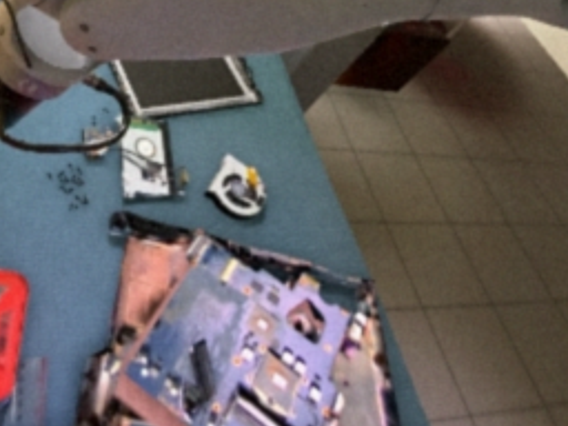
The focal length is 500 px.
**Would you say the silver hard drive at pixel [151, 143] sits under 40cm away from the camera?**
No.

**Please determine how far apart the silver hard drive at pixel [151, 143] and the motherboard at pixel [214, 367] are. A rough figure will do. Reply in plain English.**
Just about 26cm.

**the depth at the cooling fan at pixel [245, 194]? A rough figure will do. Reply in plain English.**
Close to 64cm.

